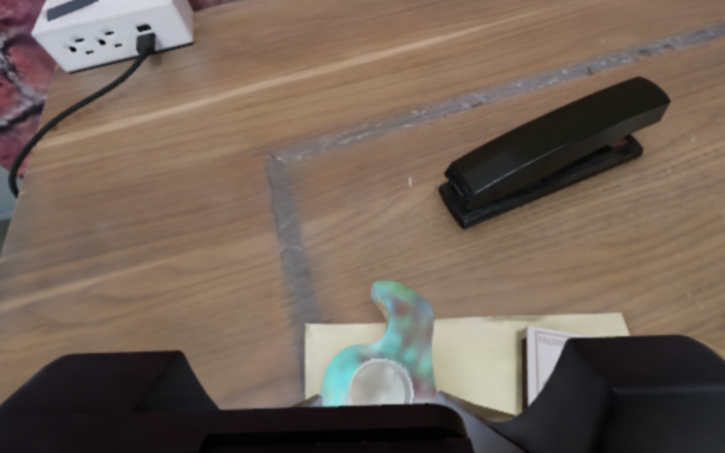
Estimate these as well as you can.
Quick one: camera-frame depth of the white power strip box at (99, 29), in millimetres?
approximately 363 millimetres
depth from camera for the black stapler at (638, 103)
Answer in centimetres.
approximately 21.5 centimetres
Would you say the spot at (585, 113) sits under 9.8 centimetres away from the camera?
no
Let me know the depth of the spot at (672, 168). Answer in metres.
approximately 0.252 metres
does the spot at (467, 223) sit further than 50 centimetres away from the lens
no
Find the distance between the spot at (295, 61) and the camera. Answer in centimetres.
approximately 36.3 centimetres
